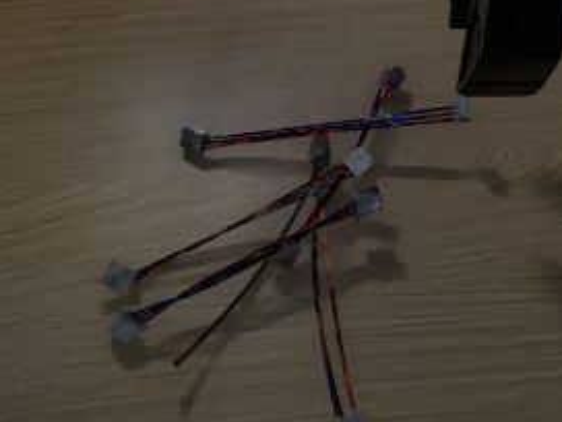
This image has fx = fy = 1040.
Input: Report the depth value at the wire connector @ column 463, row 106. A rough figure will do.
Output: 40 centimeters
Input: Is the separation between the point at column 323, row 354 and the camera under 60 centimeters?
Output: Yes
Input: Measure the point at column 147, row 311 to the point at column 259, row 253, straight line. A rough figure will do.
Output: 5 centimeters
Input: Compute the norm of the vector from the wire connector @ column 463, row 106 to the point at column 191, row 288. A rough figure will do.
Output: 13 centimeters
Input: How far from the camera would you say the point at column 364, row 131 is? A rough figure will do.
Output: 41 centimeters
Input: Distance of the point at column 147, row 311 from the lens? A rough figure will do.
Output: 36 centimeters
